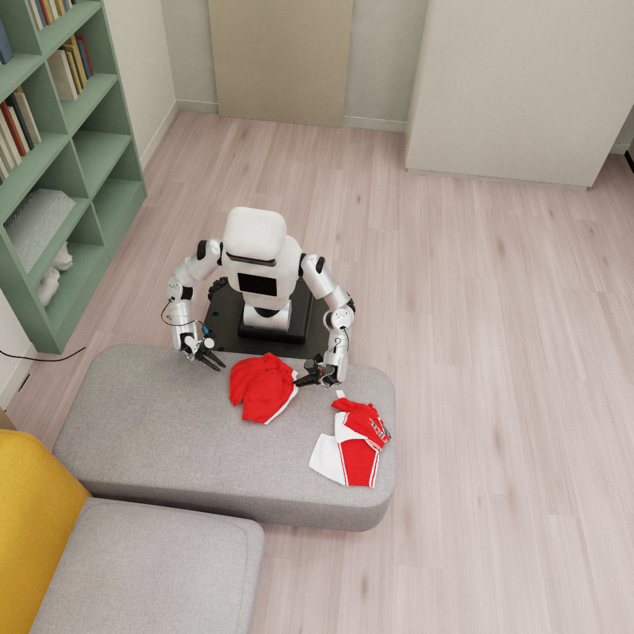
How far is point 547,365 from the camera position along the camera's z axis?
253.7 cm

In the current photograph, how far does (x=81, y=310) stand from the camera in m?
2.59

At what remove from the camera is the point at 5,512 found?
1366mm

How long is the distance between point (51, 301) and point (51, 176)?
0.57 m

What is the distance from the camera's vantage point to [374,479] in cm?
174.0

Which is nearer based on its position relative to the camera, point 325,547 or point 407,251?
point 325,547

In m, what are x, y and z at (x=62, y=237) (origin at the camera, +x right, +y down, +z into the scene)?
(-1.114, -0.348, 2.357)

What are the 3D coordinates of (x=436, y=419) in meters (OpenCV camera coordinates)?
(0.512, 0.440, 2.314)

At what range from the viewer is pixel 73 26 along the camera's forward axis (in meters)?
2.24

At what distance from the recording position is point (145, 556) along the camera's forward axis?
1542 mm

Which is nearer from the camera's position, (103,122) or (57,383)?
(57,383)

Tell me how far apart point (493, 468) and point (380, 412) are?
61.3 cm

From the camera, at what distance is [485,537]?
1989mm

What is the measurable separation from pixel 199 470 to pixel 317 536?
1.767ft

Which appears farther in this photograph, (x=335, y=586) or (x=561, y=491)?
(x=561, y=491)

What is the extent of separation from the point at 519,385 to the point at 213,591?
63.17 inches

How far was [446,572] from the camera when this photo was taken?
1.90 meters
